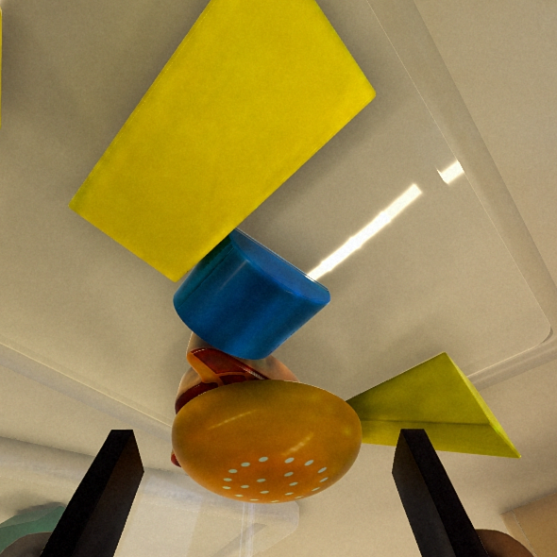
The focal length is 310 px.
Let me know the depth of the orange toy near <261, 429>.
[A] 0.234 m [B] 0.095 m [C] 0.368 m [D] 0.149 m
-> [B] 0.095 m
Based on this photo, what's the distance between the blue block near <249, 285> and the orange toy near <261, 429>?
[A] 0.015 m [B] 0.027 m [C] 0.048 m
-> [C] 0.048 m
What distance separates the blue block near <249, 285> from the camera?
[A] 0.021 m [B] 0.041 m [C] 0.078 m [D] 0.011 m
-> [C] 0.078 m
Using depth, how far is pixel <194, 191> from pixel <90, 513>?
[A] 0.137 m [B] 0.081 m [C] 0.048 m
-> [B] 0.081 m
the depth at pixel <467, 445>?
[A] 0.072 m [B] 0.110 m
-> [B] 0.110 m
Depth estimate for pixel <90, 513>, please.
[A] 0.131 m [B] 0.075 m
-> [B] 0.075 m
